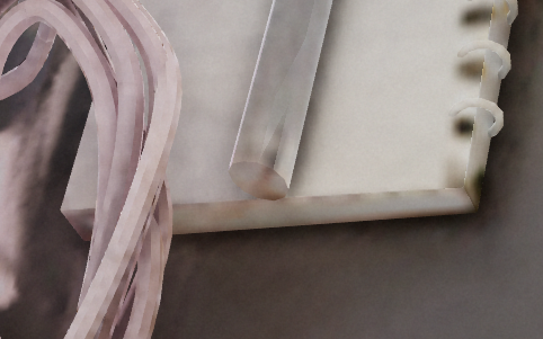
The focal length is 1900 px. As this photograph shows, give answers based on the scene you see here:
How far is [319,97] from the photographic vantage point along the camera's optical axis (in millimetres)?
319

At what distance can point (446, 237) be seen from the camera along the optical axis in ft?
0.985

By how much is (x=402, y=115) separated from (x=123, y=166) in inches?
1.92

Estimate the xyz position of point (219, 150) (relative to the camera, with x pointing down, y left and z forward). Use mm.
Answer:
(-3, 9, 321)

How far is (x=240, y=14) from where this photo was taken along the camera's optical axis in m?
0.340

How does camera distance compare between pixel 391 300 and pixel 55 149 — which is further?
pixel 55 149

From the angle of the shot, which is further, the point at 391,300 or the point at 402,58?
the point at 402,58

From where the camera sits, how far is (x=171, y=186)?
0.320 metres

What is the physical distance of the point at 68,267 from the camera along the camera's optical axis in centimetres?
33.2

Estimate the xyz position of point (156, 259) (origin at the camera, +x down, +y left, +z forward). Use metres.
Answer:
(0.014, 0.018, 0.290)

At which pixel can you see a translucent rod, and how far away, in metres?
(260, 174), 0.304 metres

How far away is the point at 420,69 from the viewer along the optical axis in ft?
1.031

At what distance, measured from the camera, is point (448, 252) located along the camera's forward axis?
11.73 inches

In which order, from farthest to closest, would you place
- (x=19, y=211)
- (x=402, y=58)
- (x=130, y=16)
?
(x=19, y=211) > (x=402, y=58) > (x=130, y=16)

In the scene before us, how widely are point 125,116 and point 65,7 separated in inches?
0.86

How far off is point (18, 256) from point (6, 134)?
1.31 inches

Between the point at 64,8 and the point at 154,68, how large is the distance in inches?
0.70

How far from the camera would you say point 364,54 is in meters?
0.322
